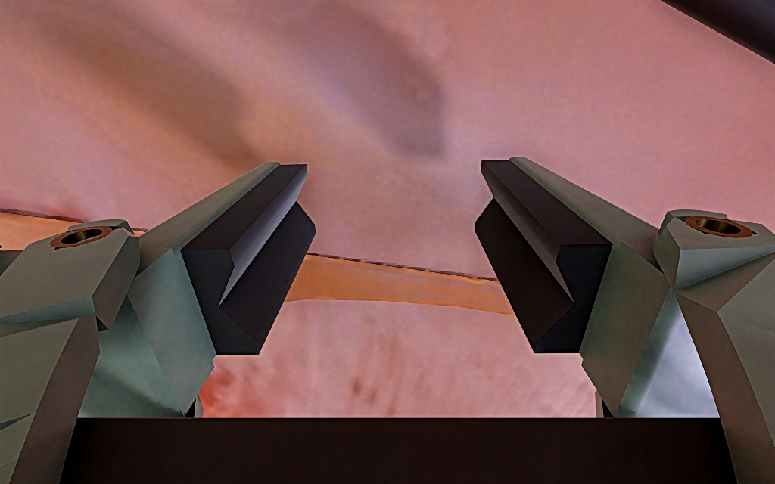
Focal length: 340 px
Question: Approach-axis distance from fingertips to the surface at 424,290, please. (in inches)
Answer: Around 0.5in.

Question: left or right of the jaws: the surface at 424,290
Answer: Right.

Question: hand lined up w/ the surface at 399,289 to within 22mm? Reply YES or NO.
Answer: NO.

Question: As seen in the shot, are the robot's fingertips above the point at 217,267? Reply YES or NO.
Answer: YES.

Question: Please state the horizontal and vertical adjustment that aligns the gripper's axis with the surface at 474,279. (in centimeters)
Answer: Right 3.1cm; down 3.8cm.

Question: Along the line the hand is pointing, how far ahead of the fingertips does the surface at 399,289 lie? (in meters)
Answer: Around 0.013m.

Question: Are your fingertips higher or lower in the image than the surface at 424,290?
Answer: Higher.

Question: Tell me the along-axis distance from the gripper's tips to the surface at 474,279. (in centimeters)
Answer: Around 1.3cm.

